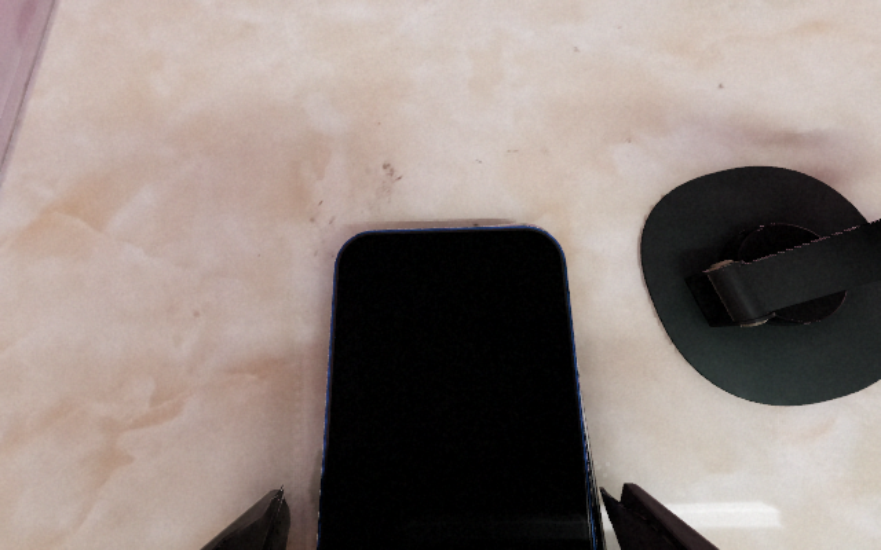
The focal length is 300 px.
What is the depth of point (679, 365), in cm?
10.3
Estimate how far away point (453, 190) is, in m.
0.121
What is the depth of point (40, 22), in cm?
17.3
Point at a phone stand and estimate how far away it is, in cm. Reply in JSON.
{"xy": [748, 304], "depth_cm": 9.1}
